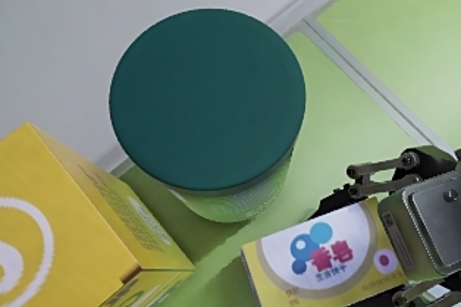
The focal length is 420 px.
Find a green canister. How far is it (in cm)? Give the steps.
Position in the image: (245, 91)
Opposite edges: (109, 102), (305, 102)
Apparent span = 305 − 109 = 196 px
True span ≈ 10.2 cm
Distance = focal length × true span ÷ apparent span = 420 × 10.2 ÷ 196 = 21.9 cm
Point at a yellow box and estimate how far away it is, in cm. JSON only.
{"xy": [62, 257], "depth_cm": 18.9}
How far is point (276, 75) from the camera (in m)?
0.225
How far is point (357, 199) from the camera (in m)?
0.291
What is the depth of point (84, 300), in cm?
18.4
